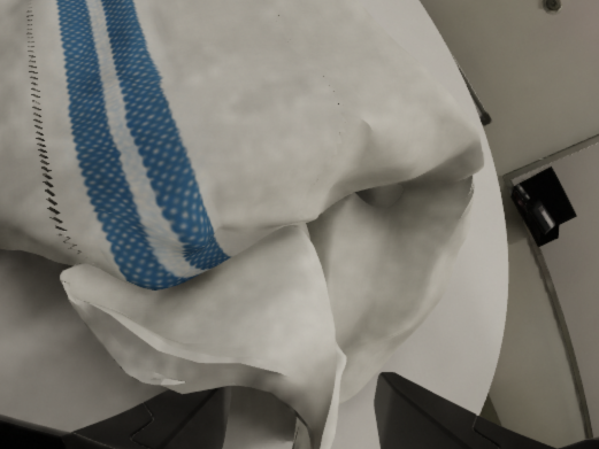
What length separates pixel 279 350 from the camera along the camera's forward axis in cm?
6.6

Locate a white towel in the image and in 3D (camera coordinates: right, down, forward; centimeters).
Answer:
(290, 225), at (-0.3, 0.0, 12.7)

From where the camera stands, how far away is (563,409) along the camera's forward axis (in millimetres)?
1476

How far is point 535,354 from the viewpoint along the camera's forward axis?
147.5 centimetres

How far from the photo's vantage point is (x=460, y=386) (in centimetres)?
28.9

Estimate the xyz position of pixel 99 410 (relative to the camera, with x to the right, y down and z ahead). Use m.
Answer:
(-0.068, 0.063, 0.118)

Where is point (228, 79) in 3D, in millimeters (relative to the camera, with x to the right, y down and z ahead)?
(-18, -37, 99)

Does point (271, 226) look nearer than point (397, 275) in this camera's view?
Yes

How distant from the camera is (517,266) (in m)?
1.390

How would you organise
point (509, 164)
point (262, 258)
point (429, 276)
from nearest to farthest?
1. point (262, 258)
2. point (429, 276)
3. point (509, 164)

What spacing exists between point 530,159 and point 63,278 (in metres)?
1.428

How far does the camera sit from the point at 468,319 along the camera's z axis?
1.085 feet

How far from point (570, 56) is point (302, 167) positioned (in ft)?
4.390

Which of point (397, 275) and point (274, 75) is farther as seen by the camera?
point (397, 275)

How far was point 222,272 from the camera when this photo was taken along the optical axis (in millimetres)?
101

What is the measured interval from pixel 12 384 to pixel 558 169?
4.757 ft

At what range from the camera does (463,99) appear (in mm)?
561

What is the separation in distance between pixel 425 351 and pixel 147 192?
24.0cm
